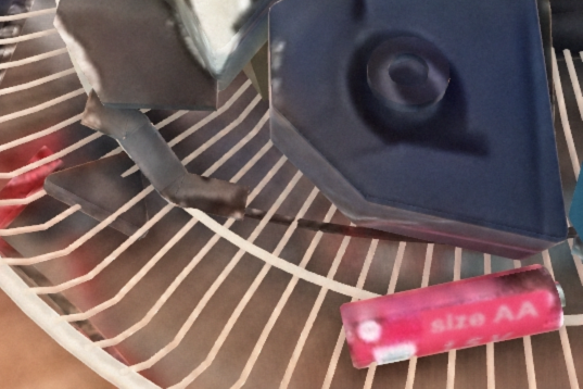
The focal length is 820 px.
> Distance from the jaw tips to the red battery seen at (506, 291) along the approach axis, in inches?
around 1 in
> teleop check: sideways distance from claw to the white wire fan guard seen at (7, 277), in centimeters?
5 cm left
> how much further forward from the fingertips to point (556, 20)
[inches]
around 3 in
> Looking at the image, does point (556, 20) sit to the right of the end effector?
yep
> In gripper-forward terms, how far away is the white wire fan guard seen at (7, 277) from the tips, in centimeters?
around 3 cm
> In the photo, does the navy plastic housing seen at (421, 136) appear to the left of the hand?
nope
